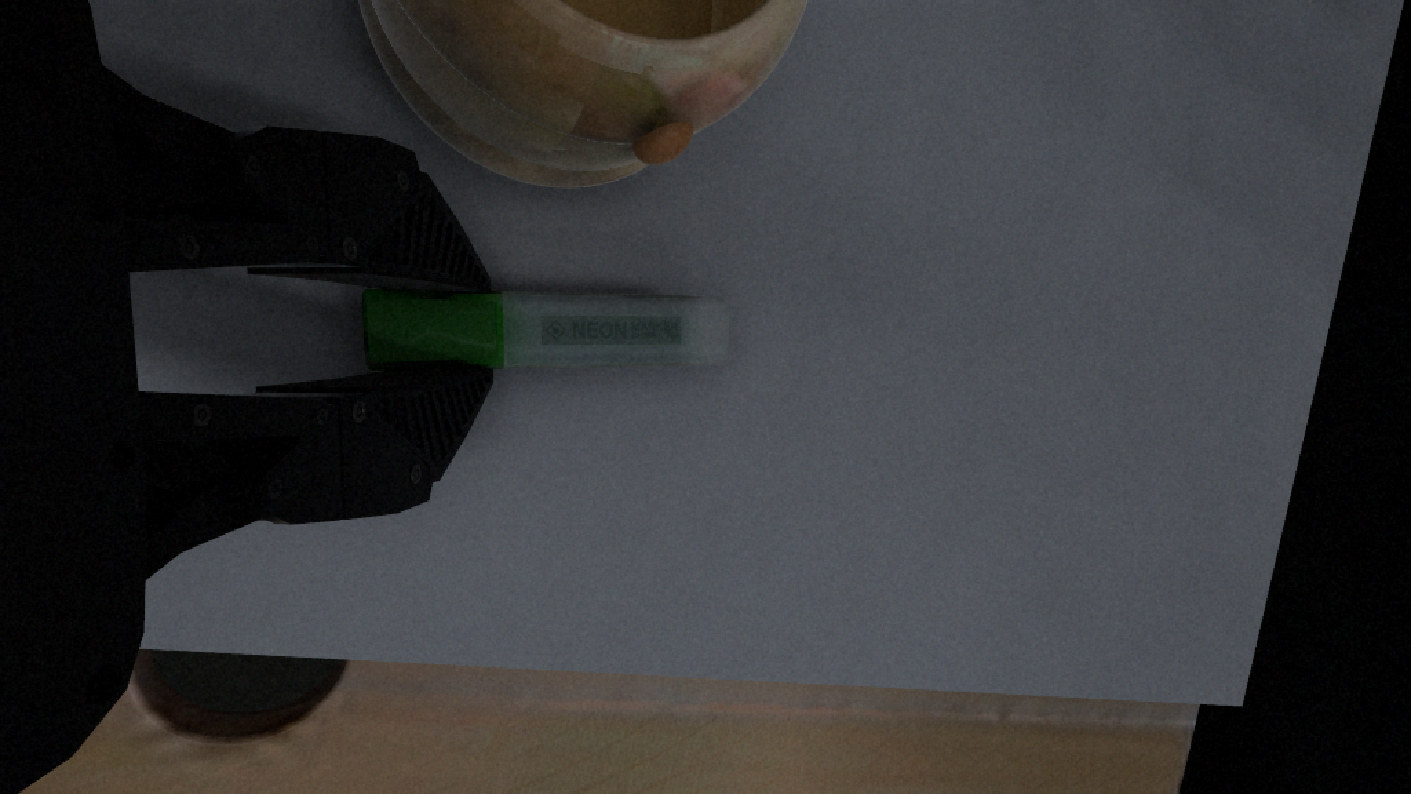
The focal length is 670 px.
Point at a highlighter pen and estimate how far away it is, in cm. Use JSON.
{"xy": [678, 341], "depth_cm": 22.2}
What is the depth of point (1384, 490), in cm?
105.6
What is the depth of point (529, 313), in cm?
20.3
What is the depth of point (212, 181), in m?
0.104
